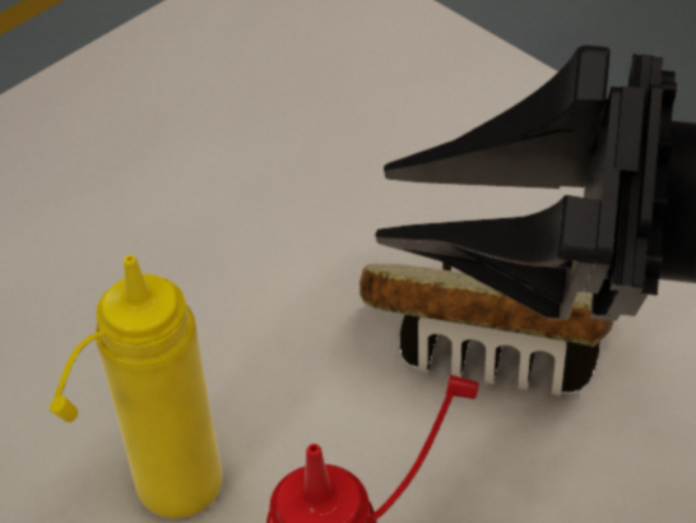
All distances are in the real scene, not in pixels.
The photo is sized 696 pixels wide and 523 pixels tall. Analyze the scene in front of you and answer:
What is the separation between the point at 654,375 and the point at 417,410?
137 millimetres

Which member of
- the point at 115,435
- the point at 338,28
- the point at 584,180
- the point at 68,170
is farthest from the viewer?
the point at 338,28

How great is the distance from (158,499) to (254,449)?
67 millimetres

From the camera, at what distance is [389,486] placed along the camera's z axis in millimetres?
764

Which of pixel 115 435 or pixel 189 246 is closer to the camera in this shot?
pixel 115 435

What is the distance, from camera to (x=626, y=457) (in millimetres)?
771

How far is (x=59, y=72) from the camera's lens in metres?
1.011

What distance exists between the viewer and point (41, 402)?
0.811 metres

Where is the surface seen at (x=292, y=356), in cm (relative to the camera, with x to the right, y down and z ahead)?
(-3.2, 5.5, 82.7)

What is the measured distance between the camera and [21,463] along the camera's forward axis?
0.783 m

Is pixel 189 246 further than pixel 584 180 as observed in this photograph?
Yes

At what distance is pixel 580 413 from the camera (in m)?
0.791

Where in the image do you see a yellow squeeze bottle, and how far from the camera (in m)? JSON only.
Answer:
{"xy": [156, 435], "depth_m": 0.697}

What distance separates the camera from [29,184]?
93.4 cm

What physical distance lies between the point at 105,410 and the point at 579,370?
0.271m

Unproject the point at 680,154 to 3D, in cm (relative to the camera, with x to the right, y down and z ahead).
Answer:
(11.4, -3.6, 48.5)

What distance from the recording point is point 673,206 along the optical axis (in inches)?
18.94

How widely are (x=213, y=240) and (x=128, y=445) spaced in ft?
0.676
